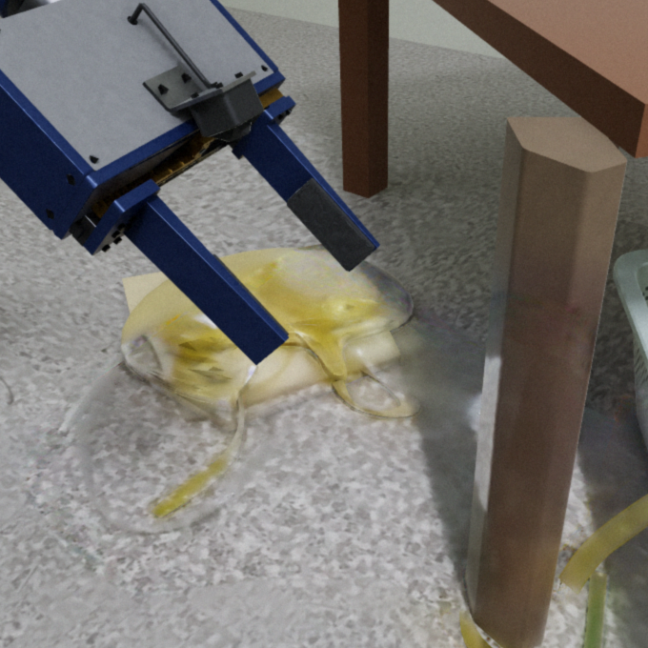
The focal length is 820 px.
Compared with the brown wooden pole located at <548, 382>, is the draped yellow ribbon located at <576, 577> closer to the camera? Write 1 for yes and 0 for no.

0

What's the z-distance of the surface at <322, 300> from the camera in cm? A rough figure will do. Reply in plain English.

It's roughly 101 cm from the lens.

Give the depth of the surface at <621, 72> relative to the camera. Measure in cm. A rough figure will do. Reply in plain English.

I'd estimate 46 cm.

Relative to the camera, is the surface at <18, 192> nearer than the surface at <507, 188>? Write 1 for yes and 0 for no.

1

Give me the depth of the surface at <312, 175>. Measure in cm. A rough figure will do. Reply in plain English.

Roughly 44 cm from the viewpoint.

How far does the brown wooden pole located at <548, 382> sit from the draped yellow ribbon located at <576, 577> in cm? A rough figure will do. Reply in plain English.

Around 19 cm, point to point.

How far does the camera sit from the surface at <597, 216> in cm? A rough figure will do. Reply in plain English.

44 cm.

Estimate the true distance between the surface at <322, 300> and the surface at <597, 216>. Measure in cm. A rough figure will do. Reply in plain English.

It's about 58 cm.

